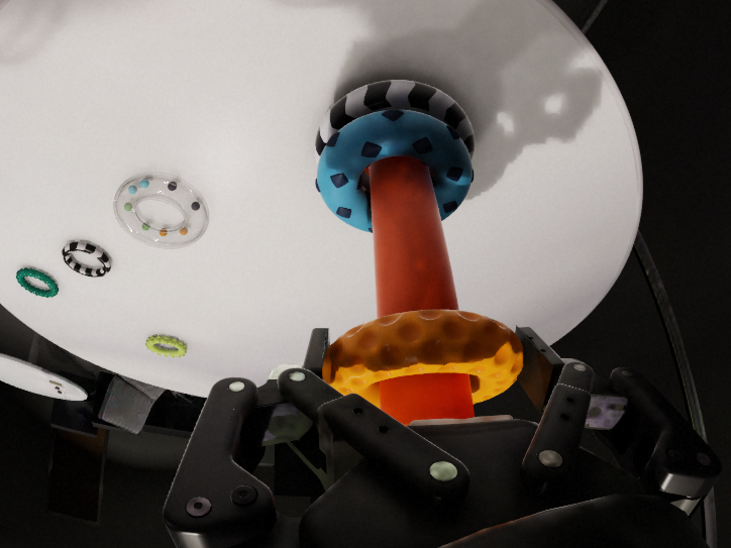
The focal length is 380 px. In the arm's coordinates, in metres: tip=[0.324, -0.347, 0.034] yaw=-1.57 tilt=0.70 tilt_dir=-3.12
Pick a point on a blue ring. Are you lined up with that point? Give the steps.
Blue ring: pixel (386, 134)
Going straight down, the gripper lands at: (396, 156)
Error right in the image ≈ -0.012 m
Error up in the image ≈ 0.038 m
Image right, in the arm's axes = (cos(yaw), sin(yaw)) = (cos(-1.57), sin(-1.57)) = (0.001, -1.000)
Image up, in the arm's axes = (-sin(yaw), cos(yaw)) = (1.000, 0.001)
Move = error right * image right + error up * image up = -0.012 * (0.001, -1.000) + 0.038 * (1.000, 0.001) = (0.038, 0.012) m
New position = tip + move = (0.324, -0.347) + (0.038, 0.012) = (0.362, -0.335) m
Distance to move = sqrt(0.038^2 + 0.012^2) = 0.040 m
Lined up (within 0.02 m)? 0.040 >= 0.02, so no
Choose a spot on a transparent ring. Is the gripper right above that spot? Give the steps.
Transparent ring: pixel (136, 225)
Going straight down, the gripper lands at: (396, 156)
Error right in the image ≈ -0.210 m
Error up in the image ≈ -0.056 m
Image right, in the arm's axes = (cos(yaw), sin(yaw)) = (cos(-1.57), sin(-1.57)) = (0.001, -1.000)
Image up, in the arm's axes = (-sin(yaw), cos(yaw)) = (1.000, 0.001)
Move = error right * image right + error up * image up = -0.210 * (0.001, -1.000) + (-0.056) * (1.000, 0.001) = (-0.056, 0.210) m
New position = tip + move = (0.324, -0.347) + (-0.056, 0.210) = (0.268, -0.137) m
Distance to move = sqrt((-0.056)^2 + 0.210^2) = 0.217 m
Lined up (within 0.02 m)? 0.217 >= 0.02, so no
